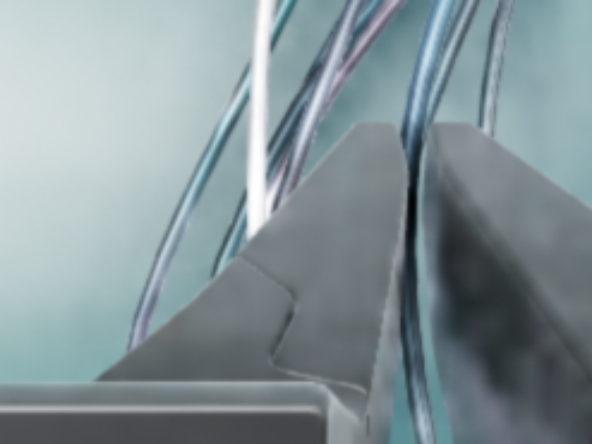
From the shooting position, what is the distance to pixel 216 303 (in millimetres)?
72

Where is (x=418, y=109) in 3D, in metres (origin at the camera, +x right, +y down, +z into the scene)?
(0.012, -0.011, 0.112)

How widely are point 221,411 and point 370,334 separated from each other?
1.21 inches

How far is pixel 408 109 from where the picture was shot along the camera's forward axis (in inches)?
4.42

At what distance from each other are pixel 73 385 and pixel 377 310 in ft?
0.110

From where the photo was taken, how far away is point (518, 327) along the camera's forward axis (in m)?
0.077

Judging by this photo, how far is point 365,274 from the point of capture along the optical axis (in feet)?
0.249

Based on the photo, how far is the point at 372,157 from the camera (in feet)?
0.322

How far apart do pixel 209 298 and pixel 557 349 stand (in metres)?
0.021

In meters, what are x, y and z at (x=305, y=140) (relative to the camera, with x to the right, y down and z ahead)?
(0.001, -0.010, 0.146)

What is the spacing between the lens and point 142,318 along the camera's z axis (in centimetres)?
15.2

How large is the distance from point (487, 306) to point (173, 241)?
0.072m

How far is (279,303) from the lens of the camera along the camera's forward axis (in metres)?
0.072

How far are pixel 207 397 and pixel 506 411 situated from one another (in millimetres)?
47

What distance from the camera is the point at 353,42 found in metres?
0.149

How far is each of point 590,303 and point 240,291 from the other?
0.071 ft

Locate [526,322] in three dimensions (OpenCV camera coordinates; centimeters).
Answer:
(1.5, 0.7, 7.5)

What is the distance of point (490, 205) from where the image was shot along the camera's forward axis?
88 mm
